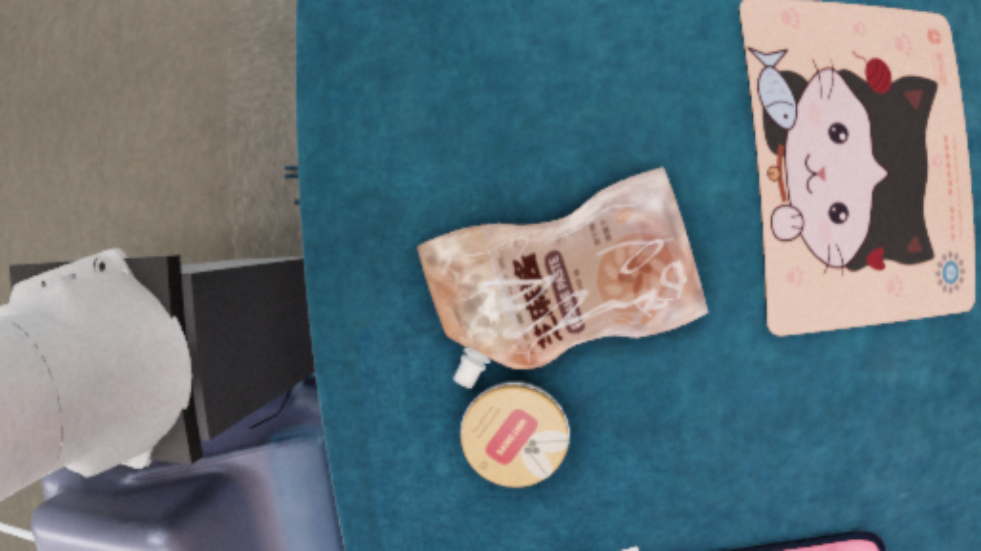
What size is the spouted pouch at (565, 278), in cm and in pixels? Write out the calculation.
True span ≈ 17.9 cm
Edge pixels: (440, 317), (688, 241)
Apparent span = √((688 - 440)² + (317 - 241)²) = 259 px
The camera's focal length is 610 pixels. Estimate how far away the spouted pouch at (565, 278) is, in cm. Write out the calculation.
Depth = focal length × true span / apparent span = 610 × 17.9 / 259 = 42.2 cm
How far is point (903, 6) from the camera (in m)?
0.415
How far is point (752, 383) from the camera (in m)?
0.434
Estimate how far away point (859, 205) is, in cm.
42.2
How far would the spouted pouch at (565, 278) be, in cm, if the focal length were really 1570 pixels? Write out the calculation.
Depth = focal length × true span / apparent span = 1570 × 17.9 / 259 = 108.5 cm
